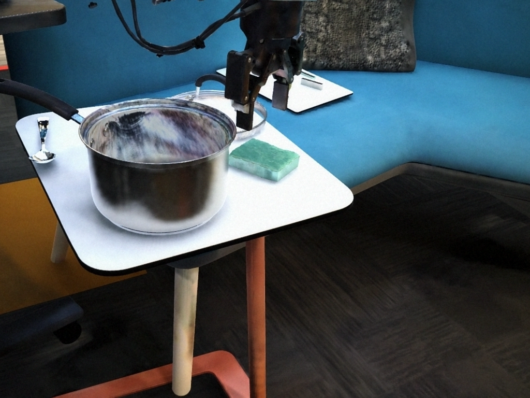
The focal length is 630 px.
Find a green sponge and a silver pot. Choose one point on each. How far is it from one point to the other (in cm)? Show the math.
Green sponge: pixel (264, 161), depth: about 84.0 cm
Silver pot: pixel (142, 161), depth: about 81.7 cm
Gap in the image plane: about 15.9 cm
Depth gap = 84.0 - 81.7 = 2.3 cm
Distance = sqrt(gap in the image plane^2 + depth gap^2) = sqrt(15.9^2 + 2.3^2) = 16.1 cm
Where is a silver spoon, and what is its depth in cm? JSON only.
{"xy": [46, 155], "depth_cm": 84.5}
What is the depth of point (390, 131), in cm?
144.7
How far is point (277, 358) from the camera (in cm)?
141.1
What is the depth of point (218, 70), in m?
1.616
